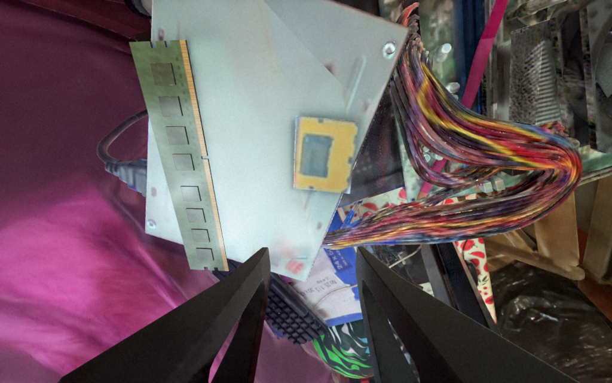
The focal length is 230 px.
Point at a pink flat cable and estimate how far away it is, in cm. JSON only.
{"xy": [476, 80], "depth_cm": 14.6}
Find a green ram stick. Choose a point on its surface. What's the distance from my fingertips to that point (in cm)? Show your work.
Where the fingertips would meet: at (312, 257), depth ≈ 11.2 cm
Green ram stick: at (171, 77), depth ≈ 11.1 cm
Forward = object depth - fingertip depth = 11.1 - 11.2 = -0.1 cm
Right of the fingertips ≈ -6.7 cm
Down from the fingertips ≈ -8.5 cm
Straight-line distance = sqrt(forward^2 + right^2 + down^2) = sqrt((-0.1)^2 + (-6.7)^2 + (-8.5)^2) = 10.8 cm
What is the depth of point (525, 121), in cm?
14.9
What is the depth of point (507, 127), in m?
0.086
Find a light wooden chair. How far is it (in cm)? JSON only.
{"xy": [560, 250], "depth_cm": 67.6}
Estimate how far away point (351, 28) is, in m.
0.099
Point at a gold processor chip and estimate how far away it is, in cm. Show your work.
Position in the image: (332, 152)
Opposite edges: (321, 190), (327, 118)
Size in the image = sqrt((327 - 321)^2 + (190 - 118)^2) = 72 px
Physical size ≈ 3.7 cm
Distance from the camera = focal length * physical size / size in the image = 230 * 3.7 / 72 = 11.8 cm
